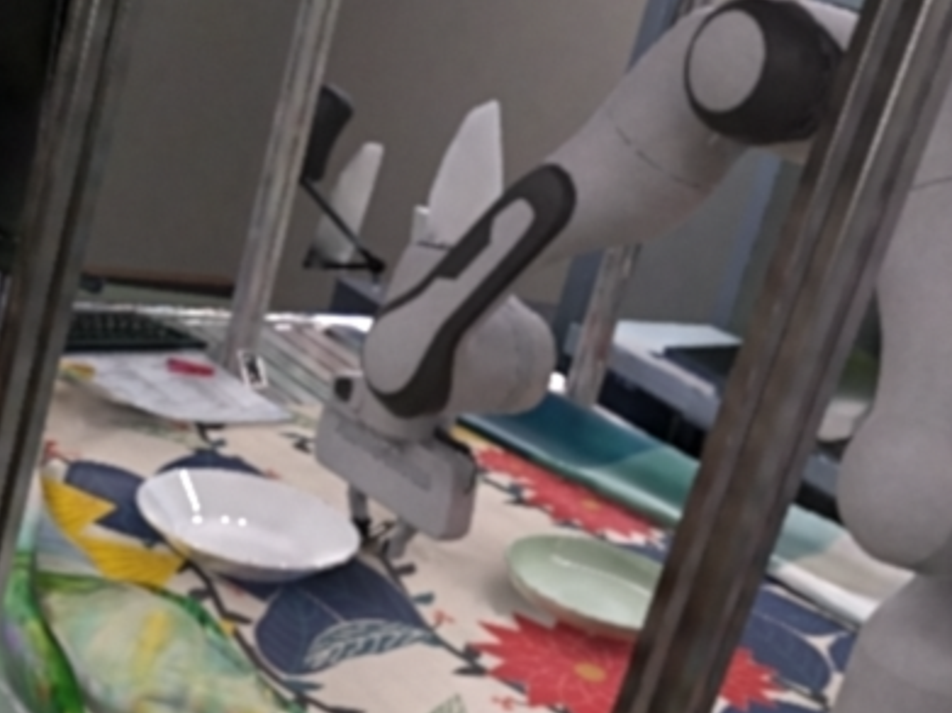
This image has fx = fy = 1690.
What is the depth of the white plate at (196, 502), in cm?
148.7
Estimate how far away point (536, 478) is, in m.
1.938
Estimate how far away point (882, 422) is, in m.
1.019
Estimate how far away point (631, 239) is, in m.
1.329
